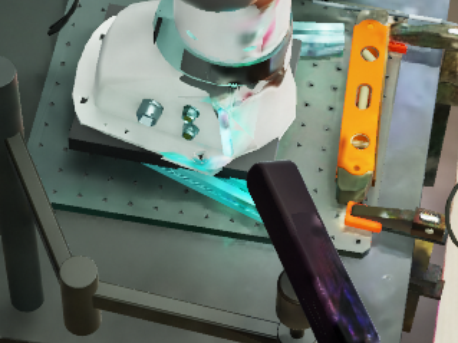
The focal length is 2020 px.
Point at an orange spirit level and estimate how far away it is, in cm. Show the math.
Location: (369, 45)
Opposite edges: (344, 105), (381, 109)
Size in pixels = sqrt((381 - 344)^2 + (109 - 105)^2) = 37 px
Physical size: about 3.8 cm
Distance from the camera = focal length * physical size / size in pixels = 2020 * 3.8 / 37 = 207.5 cm
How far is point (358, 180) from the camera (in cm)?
201.5
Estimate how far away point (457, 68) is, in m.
2.177
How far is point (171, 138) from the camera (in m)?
1.993
